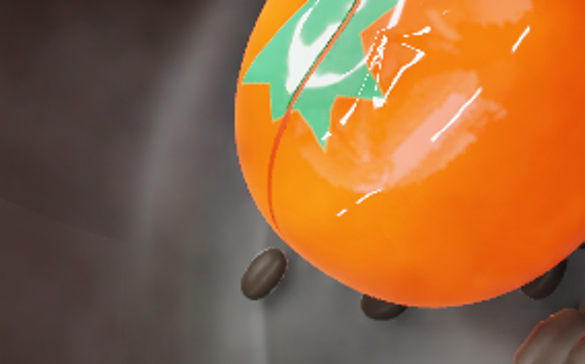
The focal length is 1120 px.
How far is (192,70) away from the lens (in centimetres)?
22.0

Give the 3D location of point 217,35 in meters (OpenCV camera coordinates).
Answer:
(-0.015, -0.029, 0.222)

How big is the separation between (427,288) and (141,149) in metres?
0.08

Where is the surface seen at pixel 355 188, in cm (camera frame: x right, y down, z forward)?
(0.8, 0.1, 14.1)

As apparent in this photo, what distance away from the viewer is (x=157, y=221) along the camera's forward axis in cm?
21.1

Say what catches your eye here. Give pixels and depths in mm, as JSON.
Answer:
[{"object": "single bean", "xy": [264, 274], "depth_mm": 197}, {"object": "toy tomato", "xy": [408, 173], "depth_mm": 137}]

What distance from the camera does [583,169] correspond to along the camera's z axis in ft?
0.47

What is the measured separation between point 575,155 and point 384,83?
0.03 meters

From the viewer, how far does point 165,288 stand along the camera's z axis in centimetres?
20.6

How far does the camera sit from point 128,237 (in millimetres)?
208

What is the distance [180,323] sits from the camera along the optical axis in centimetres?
20.3

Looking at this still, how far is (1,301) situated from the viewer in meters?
0.19

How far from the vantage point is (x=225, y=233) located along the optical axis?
0.21 metres
